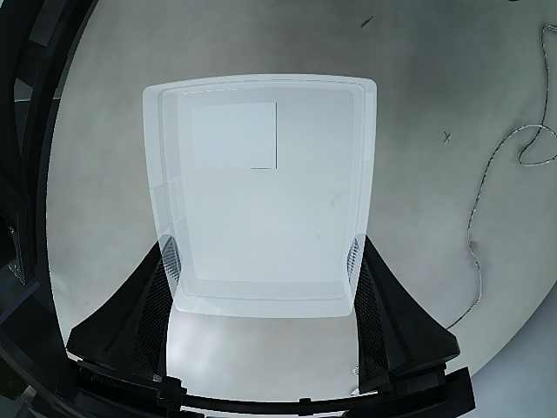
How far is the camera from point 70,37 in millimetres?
141

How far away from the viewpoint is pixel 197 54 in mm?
142

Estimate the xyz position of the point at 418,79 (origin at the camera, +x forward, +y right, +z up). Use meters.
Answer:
(0.143, 0.101, 0.093)

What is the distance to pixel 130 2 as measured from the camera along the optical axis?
12.3 cm

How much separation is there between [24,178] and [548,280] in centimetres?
73.8

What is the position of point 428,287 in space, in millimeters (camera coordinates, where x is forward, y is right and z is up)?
(205, 148, -78)

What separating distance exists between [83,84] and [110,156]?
0.072 metres

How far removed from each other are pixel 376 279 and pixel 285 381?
259mm

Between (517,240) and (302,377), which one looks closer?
(517,240)

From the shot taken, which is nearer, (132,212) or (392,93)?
(392,93)

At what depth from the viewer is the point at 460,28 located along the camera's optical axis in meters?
0.122

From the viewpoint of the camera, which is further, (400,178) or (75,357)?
(75,357)

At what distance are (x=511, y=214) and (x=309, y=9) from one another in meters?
0.264

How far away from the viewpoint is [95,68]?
14.2cm

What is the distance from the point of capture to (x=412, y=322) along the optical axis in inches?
2.82

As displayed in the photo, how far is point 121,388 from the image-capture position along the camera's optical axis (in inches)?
2.54

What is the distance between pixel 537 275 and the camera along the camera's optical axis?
20.5 centimetres
